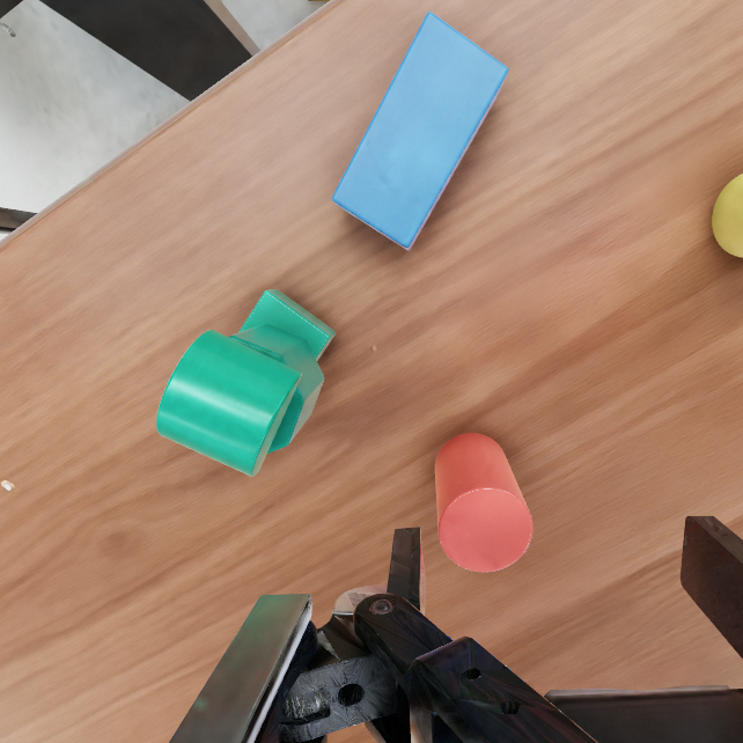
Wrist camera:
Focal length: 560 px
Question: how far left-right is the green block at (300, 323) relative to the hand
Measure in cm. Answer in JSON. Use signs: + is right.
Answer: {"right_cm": -8.1}

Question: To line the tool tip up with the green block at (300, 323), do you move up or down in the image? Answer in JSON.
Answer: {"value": "up"}

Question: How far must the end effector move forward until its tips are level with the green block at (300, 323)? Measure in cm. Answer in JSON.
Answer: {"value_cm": 5.7}

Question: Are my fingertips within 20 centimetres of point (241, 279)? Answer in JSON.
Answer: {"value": true}

